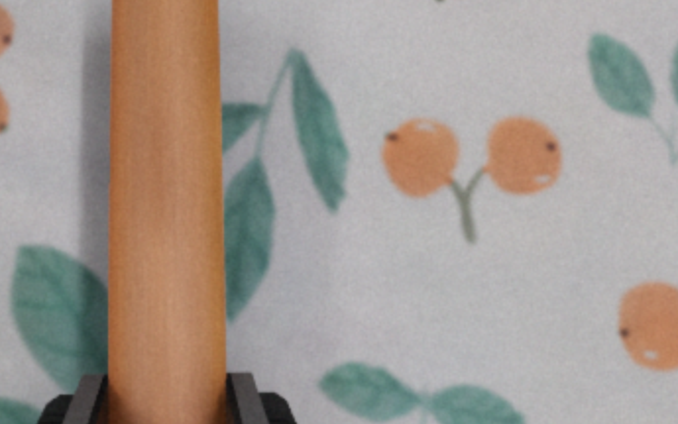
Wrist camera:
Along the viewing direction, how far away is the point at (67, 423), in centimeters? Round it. The depth of the point at (67, 423) is 12 cm.
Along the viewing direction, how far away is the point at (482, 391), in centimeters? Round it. The depth of the point at (482, 391) is 20 cm.
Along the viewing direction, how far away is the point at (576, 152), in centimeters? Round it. The depth of the point at (576, 152) is 21 cm.
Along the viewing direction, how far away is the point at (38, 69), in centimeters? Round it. The depth of the point at (38, 69) is 18 cm.
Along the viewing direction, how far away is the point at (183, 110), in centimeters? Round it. The depth of the point at (183, 110) is 15 cm.
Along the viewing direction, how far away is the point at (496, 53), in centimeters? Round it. The depth of the point at (496, 53) is 21 cm.
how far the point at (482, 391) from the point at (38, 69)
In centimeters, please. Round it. The actual distance between the point at (482, 391) and the point at (38, 69) is close to 16 cm.
